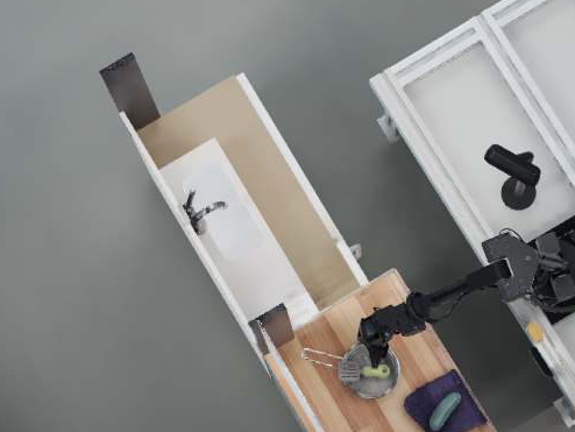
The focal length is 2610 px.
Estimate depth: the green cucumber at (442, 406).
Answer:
about 4.33 m
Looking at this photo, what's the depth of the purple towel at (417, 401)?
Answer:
about 4.35 m
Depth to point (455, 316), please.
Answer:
about 4.91 m
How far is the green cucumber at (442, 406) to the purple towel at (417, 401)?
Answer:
about 0.05 m
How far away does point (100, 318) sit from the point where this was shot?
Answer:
about 4.93 m
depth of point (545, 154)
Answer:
about 4.47 m
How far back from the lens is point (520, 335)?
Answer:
about 4.90 m
